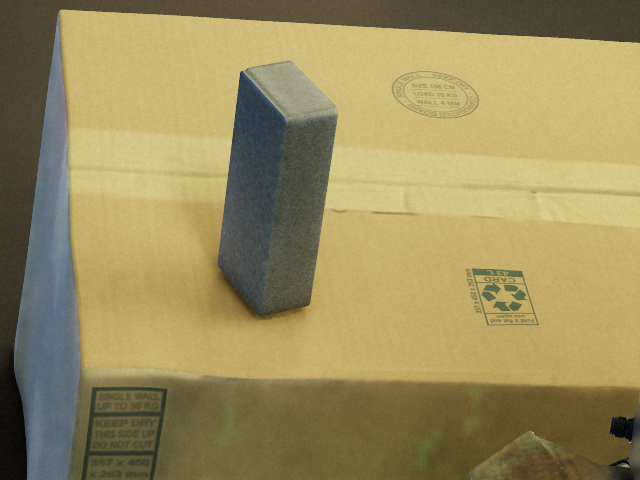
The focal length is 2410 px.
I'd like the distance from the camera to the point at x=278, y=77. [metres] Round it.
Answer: Around 1.2 m.
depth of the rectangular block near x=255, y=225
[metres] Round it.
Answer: Around 1.2 m.
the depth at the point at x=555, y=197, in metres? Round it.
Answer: Around 1.4 m.
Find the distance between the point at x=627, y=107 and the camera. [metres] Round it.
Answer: Around 1.5 m.
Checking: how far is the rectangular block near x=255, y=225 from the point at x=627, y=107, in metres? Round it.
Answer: Around 0.3 m.
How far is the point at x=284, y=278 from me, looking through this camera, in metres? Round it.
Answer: Around 1.2 m.
